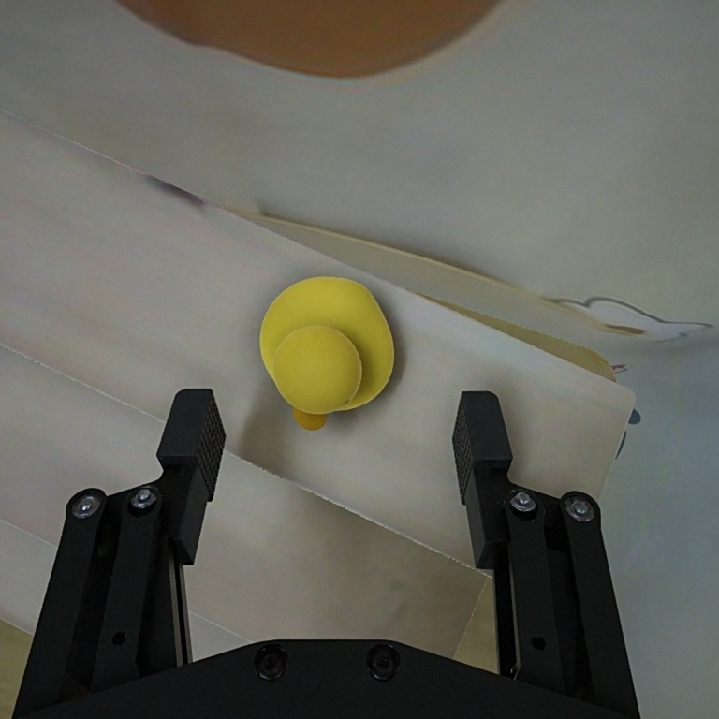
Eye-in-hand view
Prompt: Need the left-right offset of the surface at (103, 254) wrt the fingertips.
Response: 3 inches to the left

Prompt: Please report the left/right offset of the surface at (1, 405) from the gripper.
Response: 5 inches to the left

Prompt: Looking down the gripper's axis, how far ahead of the tips is the surface at (1, 405)?
Response: 2 inches

Prompt: would 5 inches of forward travel leave the gripper short of the surface at (323, 272)
Return a boolean.
Response: false

